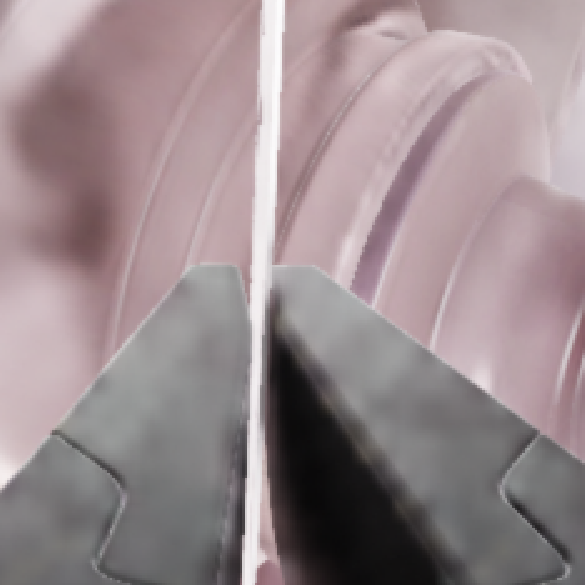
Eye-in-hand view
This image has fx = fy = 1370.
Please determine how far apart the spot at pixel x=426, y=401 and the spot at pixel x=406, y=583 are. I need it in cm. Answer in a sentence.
The 3D distance between the spot at pixel x=426, y=401 and the spot at pixel x=406, y=583 comes to 1.4 cm.
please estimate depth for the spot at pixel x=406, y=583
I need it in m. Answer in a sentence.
Measured from the camera, the spot at pixel x=406, y=583 is 0.073 m away.
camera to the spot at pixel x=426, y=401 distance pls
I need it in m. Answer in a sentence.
Looking through the camera, the spot at pixel x=426, y=401 is about 0.084 m away.
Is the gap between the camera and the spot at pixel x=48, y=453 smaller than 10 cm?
yes
